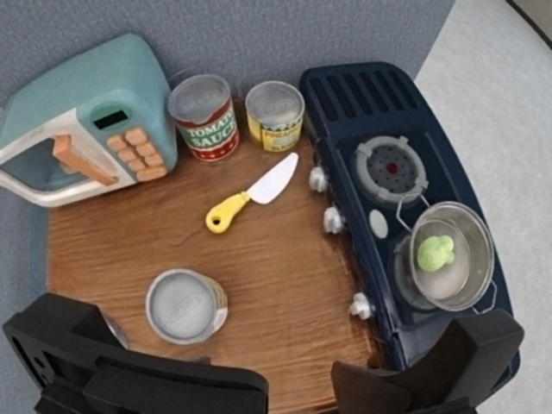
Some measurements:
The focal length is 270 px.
Give the 3D distance separating the toy knife at (233, 204) and the silver pot at (468, 235). I need it in centimetres. 25.0 centimeters
From the tomato sauce can at (206, 142), how far is the spot at (140, 164)? I need it in centimetres. 7.5 centimeters
Which one is closer to the lens, the toy knife at (233, 204) or the spot at (39, 305), in this image? the spot at (39, 305)
Judging from the image, how far is the spot at (256, 333) from the spot at (147, 322)? I need it in centimetres. 12.2 centimeters
Work out how far the spot at (354, 347) is from the camera's viewpoint. I need it in centimetres. 24.8 centimeters
Which lies at the greater depth: the spot at (188, 175) or the spot at (256, 333)? the spot at (188, 175)
